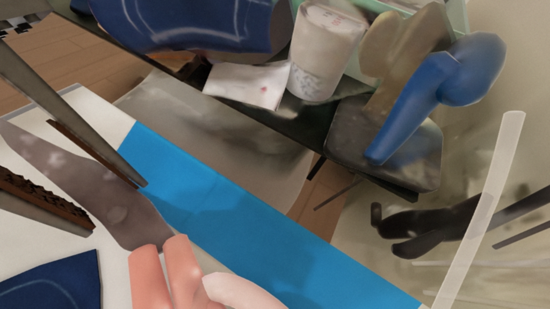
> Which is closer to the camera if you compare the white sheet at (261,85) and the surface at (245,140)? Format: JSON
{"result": "white sheet at (261,85)"}
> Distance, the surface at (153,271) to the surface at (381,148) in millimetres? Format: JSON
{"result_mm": 184}
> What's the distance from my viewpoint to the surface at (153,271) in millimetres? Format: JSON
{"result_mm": 87}
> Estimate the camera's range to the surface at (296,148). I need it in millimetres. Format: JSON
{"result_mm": 427}
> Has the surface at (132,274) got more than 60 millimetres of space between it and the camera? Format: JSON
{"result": true}
